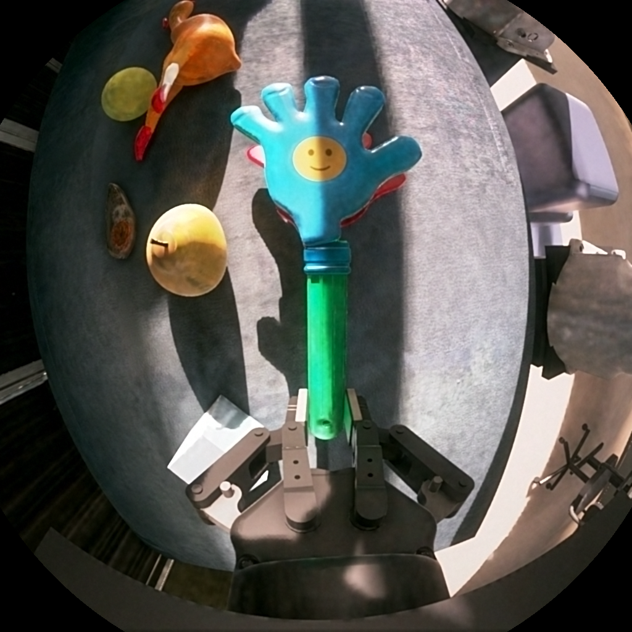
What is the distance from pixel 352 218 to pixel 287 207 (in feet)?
0.156

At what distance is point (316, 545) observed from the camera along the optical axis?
66 millimetres

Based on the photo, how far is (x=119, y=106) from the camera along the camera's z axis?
138mm

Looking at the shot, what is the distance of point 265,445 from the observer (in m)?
0.122

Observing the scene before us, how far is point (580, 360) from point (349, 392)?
11.64 inches

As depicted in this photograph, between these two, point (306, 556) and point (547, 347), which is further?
point (547, 347)

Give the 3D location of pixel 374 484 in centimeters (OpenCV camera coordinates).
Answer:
(2.4, 7.0, 8.7)

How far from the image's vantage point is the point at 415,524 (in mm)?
71

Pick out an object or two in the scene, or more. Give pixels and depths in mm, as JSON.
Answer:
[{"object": "green handled toy", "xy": [312, 197], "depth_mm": 140}, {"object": "orange rubber chicken", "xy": [212, 50], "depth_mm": 129}, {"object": "yellow green ball", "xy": [121, 102], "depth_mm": 136}, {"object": "yellow pear", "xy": [199, 251], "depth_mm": 148}]

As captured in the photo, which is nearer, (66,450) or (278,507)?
(278,507)

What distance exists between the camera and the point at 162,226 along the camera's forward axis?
12.7 centimetres

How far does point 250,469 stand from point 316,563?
0.089 m

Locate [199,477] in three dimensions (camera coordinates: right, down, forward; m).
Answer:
(-0.053, 0.074, 0.092)

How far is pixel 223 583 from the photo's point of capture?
1.170 ft

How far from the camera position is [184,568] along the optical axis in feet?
1.137

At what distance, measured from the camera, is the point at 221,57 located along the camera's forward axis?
5.57 inches

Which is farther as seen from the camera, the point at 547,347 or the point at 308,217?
the point at 547,347

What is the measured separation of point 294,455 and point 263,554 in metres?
0.050
